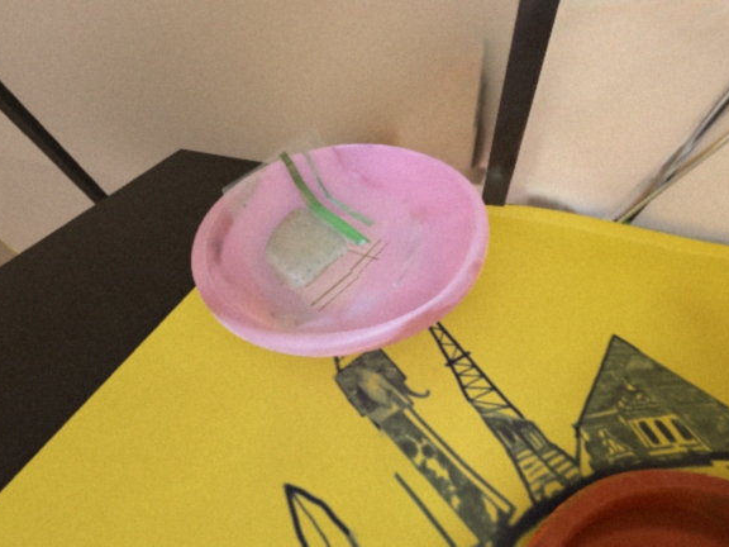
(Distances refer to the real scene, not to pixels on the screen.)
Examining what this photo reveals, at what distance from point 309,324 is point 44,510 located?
0.20 metres

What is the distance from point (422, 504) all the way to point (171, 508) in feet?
0.53

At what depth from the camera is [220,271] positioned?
0.812 feet

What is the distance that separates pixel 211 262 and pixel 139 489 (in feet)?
0.52

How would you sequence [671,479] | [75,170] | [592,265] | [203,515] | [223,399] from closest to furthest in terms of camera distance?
[671,479], [203,515], [223,399], [592,265], [75,170]

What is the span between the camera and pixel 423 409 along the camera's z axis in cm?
22.6

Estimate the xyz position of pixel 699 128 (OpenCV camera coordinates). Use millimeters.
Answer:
(292, -126, 224)

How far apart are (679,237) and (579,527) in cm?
31.4

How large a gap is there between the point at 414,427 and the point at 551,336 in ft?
0.46

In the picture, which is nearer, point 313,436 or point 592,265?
point 313,436

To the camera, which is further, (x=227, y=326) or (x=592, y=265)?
(x=592, y=265)

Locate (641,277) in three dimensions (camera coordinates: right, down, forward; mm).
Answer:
(277, 5, 265)

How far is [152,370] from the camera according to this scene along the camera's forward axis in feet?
0.94

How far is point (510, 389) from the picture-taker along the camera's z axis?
22.3 centimetres

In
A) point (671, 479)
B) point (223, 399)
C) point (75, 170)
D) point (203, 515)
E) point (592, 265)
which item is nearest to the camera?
point (671, 479)

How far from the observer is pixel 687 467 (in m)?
0.17

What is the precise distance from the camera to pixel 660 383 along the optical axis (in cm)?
20.5

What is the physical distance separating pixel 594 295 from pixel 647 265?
0.08m

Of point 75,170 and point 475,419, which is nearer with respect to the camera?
point 475,419

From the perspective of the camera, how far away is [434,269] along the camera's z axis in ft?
0.98

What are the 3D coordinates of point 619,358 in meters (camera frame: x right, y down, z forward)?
(0.212, 0.071, 0.222)

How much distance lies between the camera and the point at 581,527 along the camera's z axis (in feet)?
0.52

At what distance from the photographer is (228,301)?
21.2 cm
